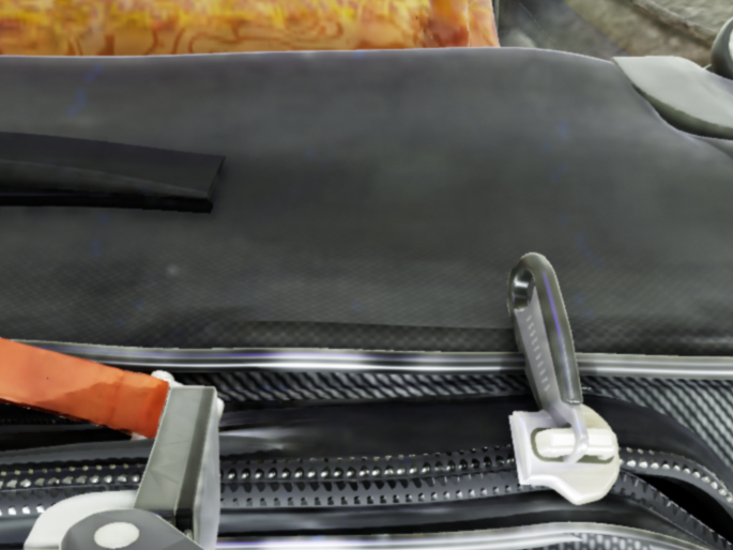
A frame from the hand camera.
So how far away from us is point 161,508 in this picture?
12.0 centimeters
Judging by depth only, is point 31,323 nearer to the viewer than point 184,245?
yep
For this image, determine the depth of point 346,212.
26.1 centimeters
I'd like the distance from the camera to point 195,538.
12.2 centimeters
Distance from point 42,70 to point 184,245?
14.1 centimeters
